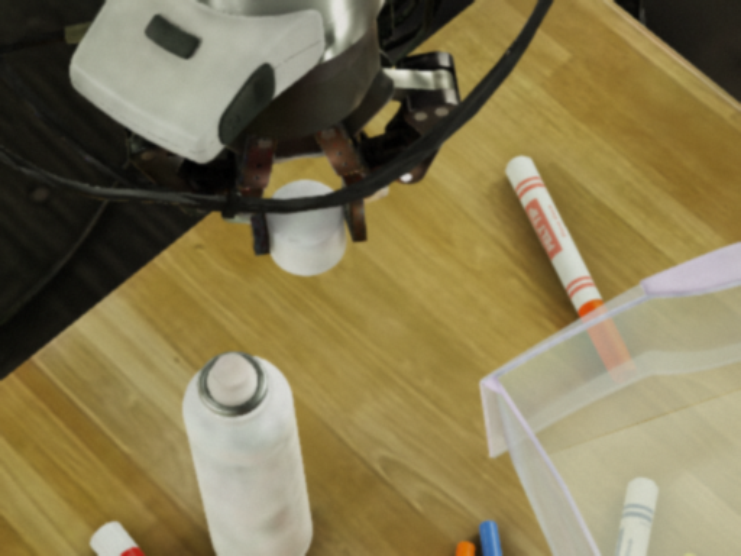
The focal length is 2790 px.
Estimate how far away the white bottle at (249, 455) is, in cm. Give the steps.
Real size ≈ 4.8 cm
Edge pixels: (194, 464), (299, 448)
Size in pixels = sqrt((299 - 194)^2 + (464 - 448)^2) = 106 px
Distance = focal length * real size / size in pixels = 2790 * 4.8 / 106 = 126.3 cm
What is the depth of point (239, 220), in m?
1.19
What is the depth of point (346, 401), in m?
1.40
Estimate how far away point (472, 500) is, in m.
1.36
